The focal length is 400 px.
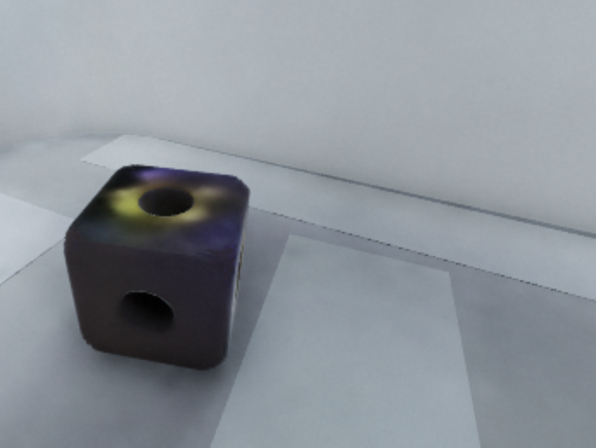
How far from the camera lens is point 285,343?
100 mm

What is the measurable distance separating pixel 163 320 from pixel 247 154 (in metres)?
0.11

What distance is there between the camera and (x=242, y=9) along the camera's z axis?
16.0 centimetres

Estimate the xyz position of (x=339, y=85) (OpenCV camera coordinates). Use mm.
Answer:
(14, -55, 165)

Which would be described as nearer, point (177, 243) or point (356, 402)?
point (177, 243)

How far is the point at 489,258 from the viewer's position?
0.477 ft

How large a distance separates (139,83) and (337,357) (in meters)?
0.15

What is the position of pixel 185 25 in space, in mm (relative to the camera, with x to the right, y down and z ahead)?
(-51, -88, 166)

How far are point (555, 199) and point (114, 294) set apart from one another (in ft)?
0.51

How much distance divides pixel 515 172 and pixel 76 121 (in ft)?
0.62

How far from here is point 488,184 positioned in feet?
0.55

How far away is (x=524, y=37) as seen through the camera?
14.9 centimetres

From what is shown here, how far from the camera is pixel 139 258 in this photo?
0.07 metres

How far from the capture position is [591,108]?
154 mm

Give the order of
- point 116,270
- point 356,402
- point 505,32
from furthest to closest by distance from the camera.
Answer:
point 505,32 > point 356,402 > point 116,270

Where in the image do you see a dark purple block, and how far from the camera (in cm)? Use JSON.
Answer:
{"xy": [161, 301], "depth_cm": 8.7}

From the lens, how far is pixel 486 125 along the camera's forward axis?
0.16 m

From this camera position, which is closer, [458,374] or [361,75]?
[458,374]
